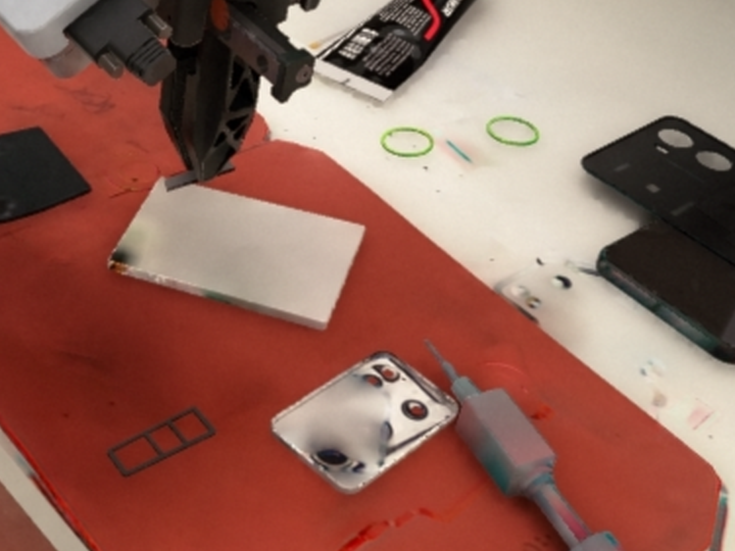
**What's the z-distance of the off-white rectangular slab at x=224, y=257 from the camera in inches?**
19.7

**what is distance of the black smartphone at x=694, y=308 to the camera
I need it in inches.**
20.8

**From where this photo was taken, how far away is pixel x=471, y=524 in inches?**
16.9

